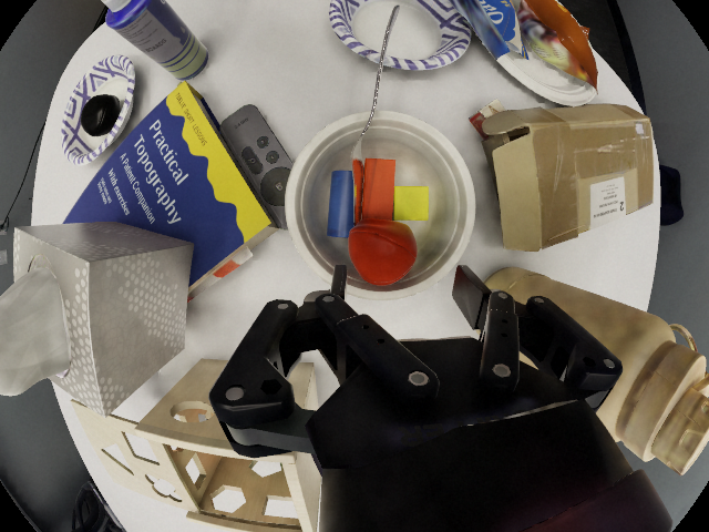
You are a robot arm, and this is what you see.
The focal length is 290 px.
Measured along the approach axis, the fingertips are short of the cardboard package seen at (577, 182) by 0.073 meters.
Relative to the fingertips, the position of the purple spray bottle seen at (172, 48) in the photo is higher.
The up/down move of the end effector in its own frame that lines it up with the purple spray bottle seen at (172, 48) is 0.195 meters up.
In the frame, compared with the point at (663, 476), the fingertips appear higher.
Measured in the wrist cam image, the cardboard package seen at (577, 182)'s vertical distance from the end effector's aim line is 0.063 meters up.
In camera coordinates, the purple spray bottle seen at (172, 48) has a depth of 0.179 meters.
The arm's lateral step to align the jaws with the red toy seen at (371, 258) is 0.014 meters to the left.
